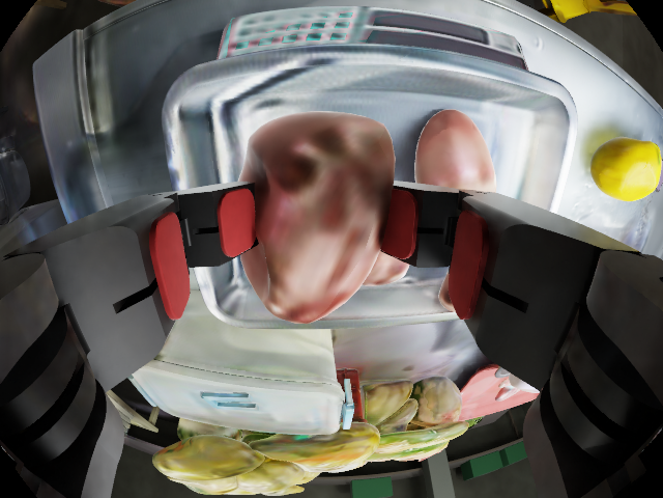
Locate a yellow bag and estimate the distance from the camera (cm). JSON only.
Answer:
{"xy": [614, 158], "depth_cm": 23.3}

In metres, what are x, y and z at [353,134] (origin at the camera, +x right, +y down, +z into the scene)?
(0.011, -0.054, 0.117)

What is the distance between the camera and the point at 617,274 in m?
0.023

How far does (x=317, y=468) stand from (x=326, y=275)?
1.640 ft

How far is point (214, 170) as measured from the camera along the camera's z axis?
0.208 metres

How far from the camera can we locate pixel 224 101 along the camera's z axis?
17.7cm

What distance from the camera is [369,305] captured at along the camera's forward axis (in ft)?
0.910

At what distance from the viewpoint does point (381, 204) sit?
0.126m

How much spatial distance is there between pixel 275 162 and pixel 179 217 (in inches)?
2.14

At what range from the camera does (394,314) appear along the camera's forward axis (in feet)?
0.893

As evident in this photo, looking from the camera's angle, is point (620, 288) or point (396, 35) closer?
point (620, 288)

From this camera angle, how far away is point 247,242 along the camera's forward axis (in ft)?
0.467

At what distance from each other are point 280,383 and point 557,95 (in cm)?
42.2

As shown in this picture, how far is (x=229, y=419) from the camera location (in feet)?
1.231

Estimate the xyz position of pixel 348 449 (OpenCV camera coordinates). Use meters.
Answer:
(0.031, 0.368, 0.390)

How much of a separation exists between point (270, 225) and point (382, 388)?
60.0 cm

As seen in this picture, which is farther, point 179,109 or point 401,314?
point 401,314
